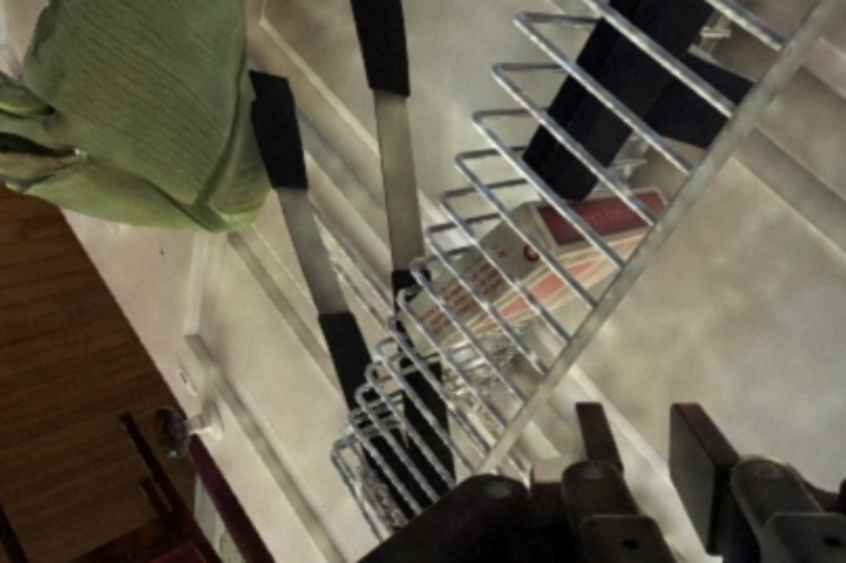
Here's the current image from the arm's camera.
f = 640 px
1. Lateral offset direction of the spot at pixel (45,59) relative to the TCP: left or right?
left
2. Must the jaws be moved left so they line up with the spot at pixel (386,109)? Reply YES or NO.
YES
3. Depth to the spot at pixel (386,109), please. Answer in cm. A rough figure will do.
approximately 27 centimetres
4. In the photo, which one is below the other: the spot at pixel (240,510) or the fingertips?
the spot at pixel (240,510)
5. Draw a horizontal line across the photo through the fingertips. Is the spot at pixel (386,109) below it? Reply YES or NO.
NO
